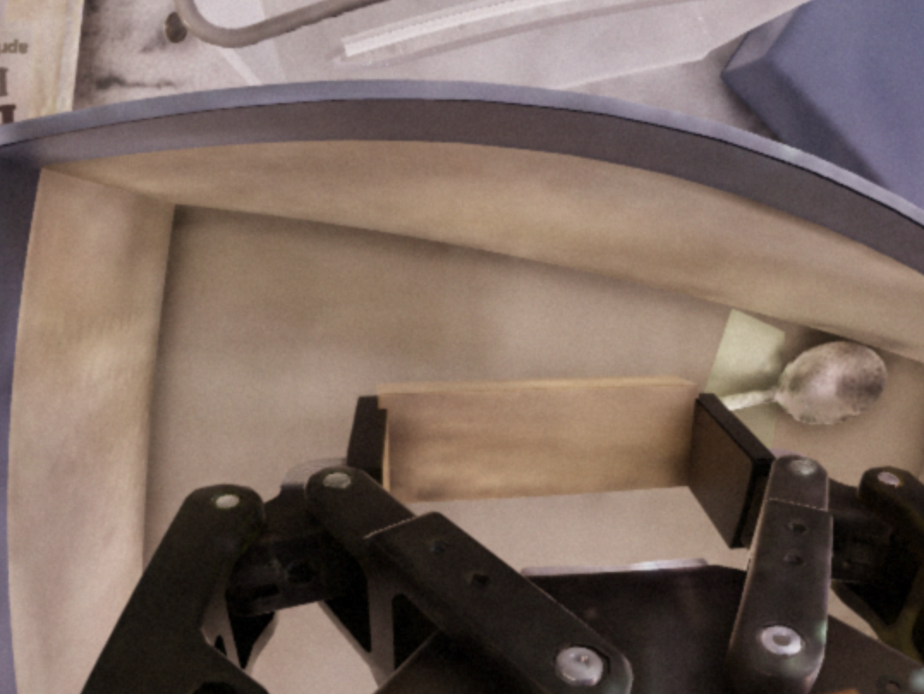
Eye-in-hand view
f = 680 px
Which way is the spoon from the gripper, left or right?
Right

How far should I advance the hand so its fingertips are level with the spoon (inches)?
Roughly 1.9in

